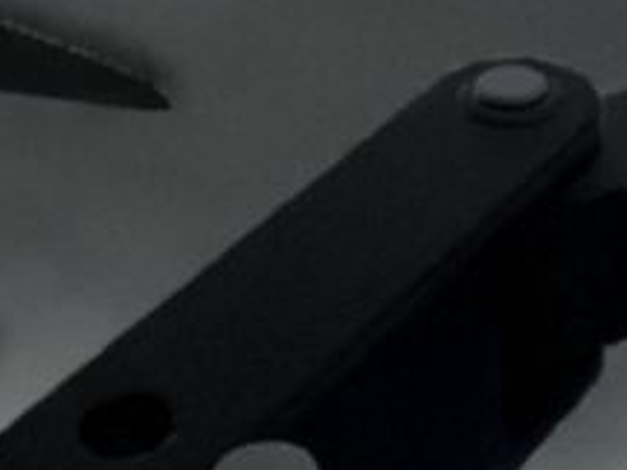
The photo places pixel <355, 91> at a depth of 288 millimeters.
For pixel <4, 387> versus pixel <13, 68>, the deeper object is pixel <4, 387>.
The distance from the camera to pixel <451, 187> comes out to 112 millimeters.
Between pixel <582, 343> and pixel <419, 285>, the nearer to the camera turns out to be pixel <419, 285>.
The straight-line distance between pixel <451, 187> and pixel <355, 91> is 177 millimeters.
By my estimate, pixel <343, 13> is 279 millimeters from the camera.
